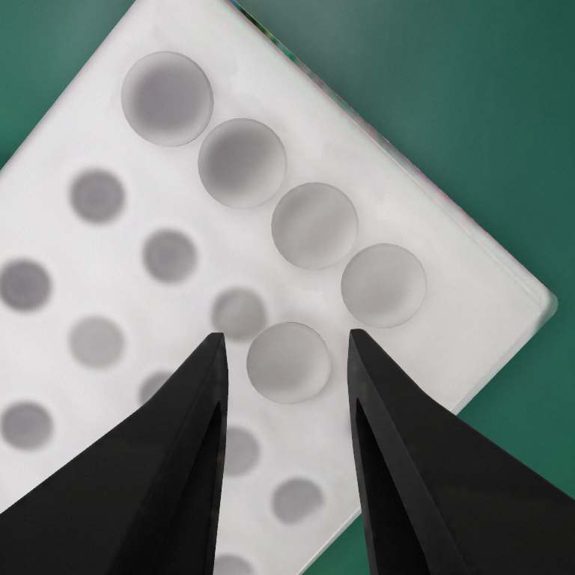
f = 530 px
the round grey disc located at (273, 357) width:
2.0 centimetres
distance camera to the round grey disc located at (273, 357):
12.5 centimetres
